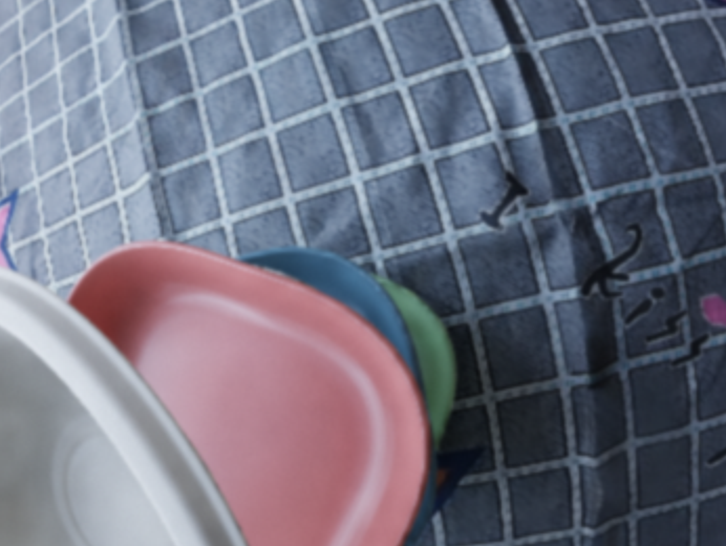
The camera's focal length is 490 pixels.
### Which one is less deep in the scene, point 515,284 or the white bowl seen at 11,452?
The white bowl seen at 11,452

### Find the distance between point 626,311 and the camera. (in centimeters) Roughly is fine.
Roughly 23 centimeters

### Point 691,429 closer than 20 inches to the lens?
Yes

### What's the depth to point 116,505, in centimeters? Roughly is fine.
Roughly 11 centimeters

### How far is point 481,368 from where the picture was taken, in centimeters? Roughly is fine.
Roughly 25 centimeters

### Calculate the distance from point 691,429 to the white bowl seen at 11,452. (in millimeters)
Roughly 313 millimeters

